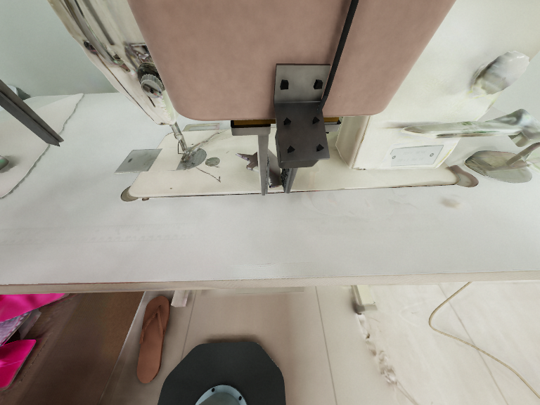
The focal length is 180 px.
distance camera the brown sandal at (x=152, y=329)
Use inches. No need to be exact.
30 in
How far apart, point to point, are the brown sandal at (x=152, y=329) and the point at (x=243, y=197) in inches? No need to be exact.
36 in
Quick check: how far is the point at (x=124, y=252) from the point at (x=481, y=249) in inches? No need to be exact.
15 in
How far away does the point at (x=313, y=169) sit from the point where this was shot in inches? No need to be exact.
11 in
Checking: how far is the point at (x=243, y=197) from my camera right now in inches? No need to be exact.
10 in
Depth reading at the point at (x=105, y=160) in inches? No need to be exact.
12 in
